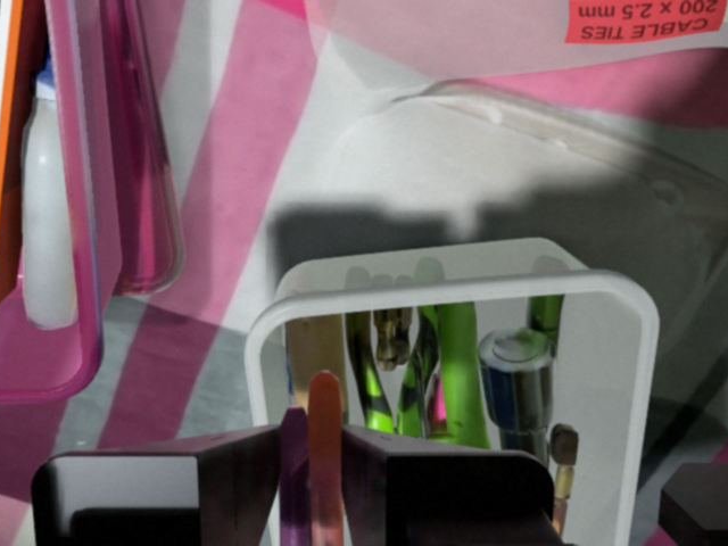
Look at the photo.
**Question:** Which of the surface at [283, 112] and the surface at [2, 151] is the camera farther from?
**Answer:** surface at [283, 112]

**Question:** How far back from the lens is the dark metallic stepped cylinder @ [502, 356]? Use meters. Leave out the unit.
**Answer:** 0.258

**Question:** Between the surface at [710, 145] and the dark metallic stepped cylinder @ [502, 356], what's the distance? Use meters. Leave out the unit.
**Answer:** 0.133

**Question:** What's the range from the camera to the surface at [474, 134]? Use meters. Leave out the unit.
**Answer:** 0.255

